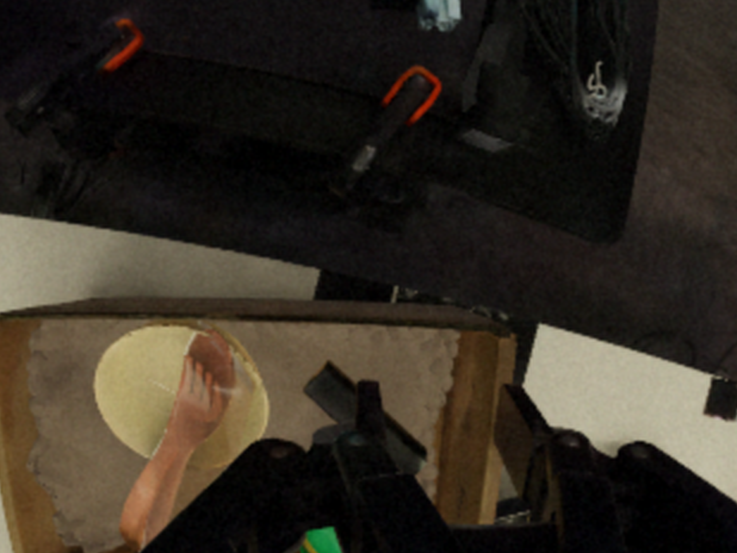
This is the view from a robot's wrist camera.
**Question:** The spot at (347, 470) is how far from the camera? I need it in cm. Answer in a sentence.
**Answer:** It's roughly 10.8 cm from the lens.

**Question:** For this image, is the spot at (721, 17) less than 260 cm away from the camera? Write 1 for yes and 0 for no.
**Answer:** 1

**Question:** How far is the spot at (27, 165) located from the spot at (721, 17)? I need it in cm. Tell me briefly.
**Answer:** approx 190.8 cm

